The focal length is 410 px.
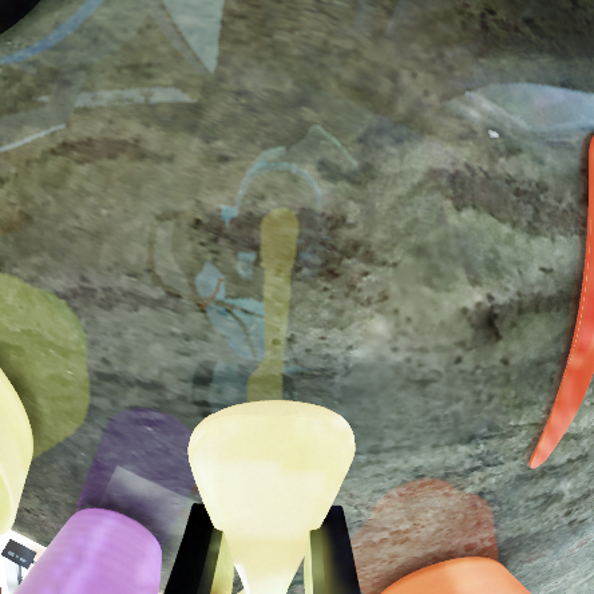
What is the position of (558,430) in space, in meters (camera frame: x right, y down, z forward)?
(0.139, 0.073, 0.179)

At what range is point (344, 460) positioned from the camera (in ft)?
0.17

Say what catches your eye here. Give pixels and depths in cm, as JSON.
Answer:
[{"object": "red knife", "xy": [581, 373], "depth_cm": 16.9}]

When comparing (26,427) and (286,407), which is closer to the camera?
(286,407)

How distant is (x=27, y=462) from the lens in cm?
15.7

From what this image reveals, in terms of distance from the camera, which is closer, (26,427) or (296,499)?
(296,499)

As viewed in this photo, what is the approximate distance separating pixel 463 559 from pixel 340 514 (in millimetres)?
208

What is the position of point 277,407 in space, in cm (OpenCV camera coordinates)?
(-0.2, 1.3, 4.6)

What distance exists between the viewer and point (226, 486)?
0.178 ft

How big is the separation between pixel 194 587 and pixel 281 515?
0.061 ft

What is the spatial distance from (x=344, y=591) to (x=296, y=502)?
17 mm

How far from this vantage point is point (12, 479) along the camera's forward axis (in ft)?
0.44

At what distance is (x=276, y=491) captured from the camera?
2.19 inches

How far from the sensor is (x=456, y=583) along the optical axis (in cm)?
18.5

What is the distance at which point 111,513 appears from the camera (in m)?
0.18

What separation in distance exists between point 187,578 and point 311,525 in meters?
0.02

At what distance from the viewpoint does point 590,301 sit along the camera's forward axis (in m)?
0.15
